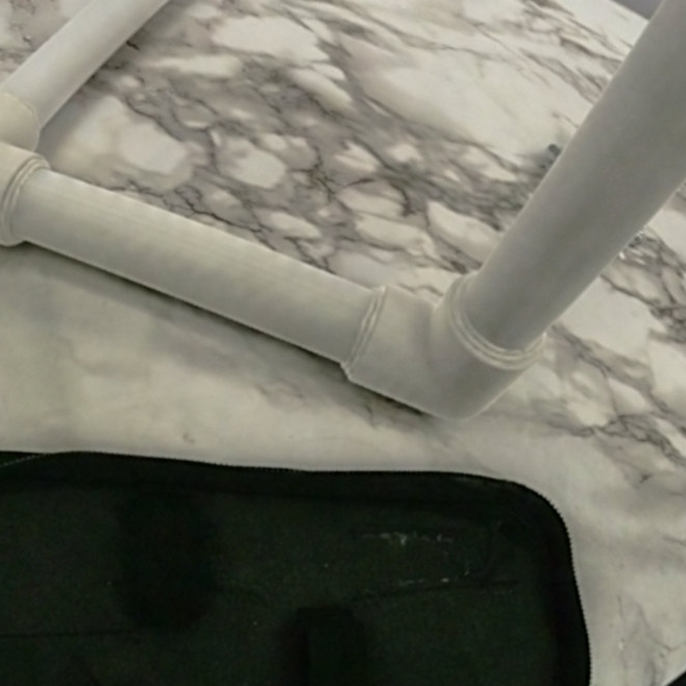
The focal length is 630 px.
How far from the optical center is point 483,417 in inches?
8.74

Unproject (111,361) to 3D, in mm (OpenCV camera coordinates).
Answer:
(-76, 5, 197)

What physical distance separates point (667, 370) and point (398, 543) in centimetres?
15.5

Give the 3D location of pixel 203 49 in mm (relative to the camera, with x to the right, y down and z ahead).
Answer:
(-65, -145, 283)

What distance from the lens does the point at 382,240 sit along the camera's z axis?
249mm

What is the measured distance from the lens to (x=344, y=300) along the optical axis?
0.630ft

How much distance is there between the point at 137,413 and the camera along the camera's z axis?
19.1cm

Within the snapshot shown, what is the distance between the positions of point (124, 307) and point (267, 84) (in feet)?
0.446

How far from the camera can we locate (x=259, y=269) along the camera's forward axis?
190 mm

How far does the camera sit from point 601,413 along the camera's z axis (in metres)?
0.237

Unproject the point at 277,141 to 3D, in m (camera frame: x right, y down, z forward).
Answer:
(-0.027, -0.087, 0.262)

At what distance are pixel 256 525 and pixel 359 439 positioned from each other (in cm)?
4.6

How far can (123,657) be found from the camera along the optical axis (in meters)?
0.153

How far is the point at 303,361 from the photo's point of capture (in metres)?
0.215

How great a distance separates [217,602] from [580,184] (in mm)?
144

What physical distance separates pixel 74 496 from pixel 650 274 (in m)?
0.268

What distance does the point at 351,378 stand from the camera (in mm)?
199
